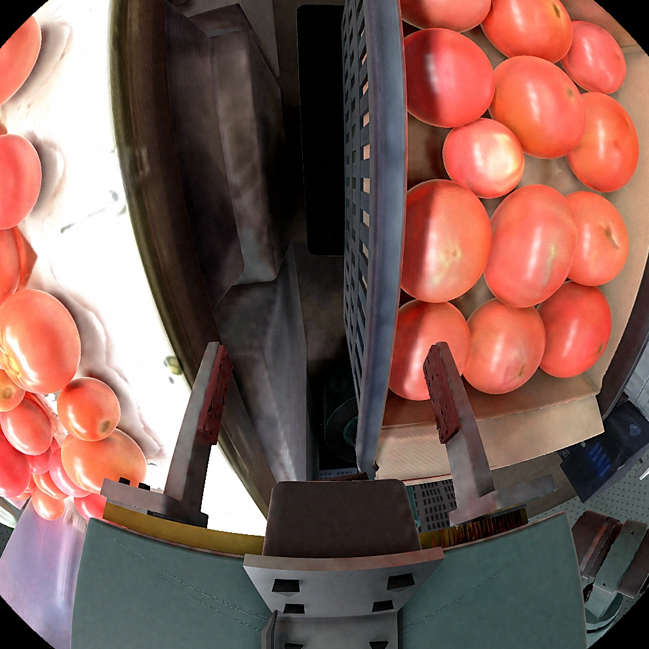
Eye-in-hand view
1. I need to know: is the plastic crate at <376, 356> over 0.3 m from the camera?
nope
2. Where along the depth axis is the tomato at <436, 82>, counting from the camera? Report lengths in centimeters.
13.1
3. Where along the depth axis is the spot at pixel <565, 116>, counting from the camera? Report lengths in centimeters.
11.9
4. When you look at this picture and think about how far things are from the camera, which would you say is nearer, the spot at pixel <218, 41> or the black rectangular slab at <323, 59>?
black rectangular slab at <323, 59>
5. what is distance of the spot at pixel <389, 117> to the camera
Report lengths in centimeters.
10.1
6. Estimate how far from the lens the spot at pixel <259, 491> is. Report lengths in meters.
0.334
